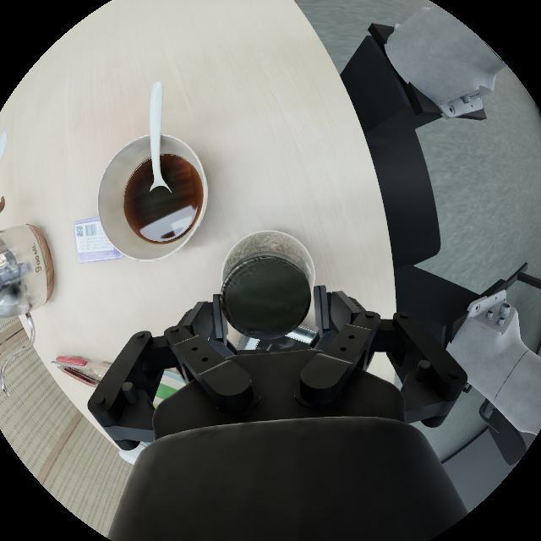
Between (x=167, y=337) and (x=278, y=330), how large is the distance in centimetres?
8.9

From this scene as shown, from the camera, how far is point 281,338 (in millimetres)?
265

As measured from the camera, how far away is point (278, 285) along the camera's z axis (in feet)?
0.501

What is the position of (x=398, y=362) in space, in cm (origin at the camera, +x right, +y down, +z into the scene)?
(6.5, 4.6, 8.9)

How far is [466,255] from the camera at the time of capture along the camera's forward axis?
40.11 inches

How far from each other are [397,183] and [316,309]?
30.95 inches

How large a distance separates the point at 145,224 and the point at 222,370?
19.9 centimetres

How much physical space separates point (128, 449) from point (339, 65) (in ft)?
4.497

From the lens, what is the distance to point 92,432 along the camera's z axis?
58.7 cm

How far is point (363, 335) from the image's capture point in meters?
0.078

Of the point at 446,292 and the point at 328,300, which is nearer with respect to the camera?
the point at 328,300

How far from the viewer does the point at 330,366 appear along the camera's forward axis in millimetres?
60

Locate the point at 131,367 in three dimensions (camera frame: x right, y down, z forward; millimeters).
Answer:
(-57, 40, 70)

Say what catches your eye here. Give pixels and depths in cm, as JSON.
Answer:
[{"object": "coffee bowl", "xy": [129, 223], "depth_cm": 19.9}, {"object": "white spoon", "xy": [155, 155], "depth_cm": 15.8}]

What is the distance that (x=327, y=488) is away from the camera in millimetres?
15

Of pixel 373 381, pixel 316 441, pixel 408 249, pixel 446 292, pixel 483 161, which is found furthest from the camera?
pixel 483 161

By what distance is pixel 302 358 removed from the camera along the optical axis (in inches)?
3.06

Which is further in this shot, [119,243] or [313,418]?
[119,243]
